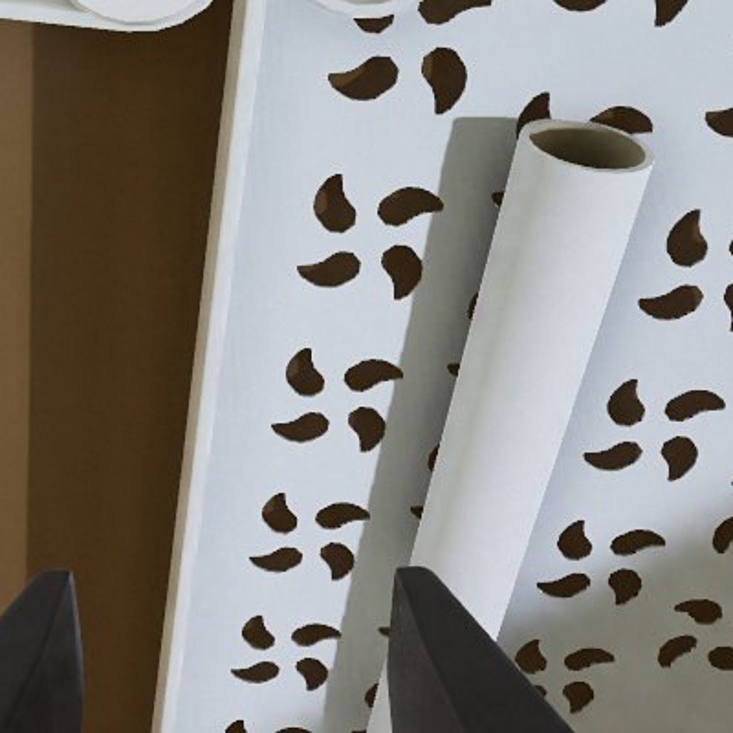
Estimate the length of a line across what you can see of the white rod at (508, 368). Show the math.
True span ~ 1.7 cm
Edge pixels: (463, 354), (577, 391)
Span in pixels = sqrt((577 - 463)**2 + (391 - 354)**2) = 120 px
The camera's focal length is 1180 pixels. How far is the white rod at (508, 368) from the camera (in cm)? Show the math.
Distance = focal length * true span / span in pixels = 1180 * 1.7 / 120 = 16.7 cm
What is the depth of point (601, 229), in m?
0.151
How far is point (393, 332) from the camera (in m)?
0.179
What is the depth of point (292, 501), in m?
0.199
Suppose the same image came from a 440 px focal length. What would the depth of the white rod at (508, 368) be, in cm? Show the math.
Distance = focal length * true span / span in pixels = 440 * 1.7 / 120 = 6.2 cm
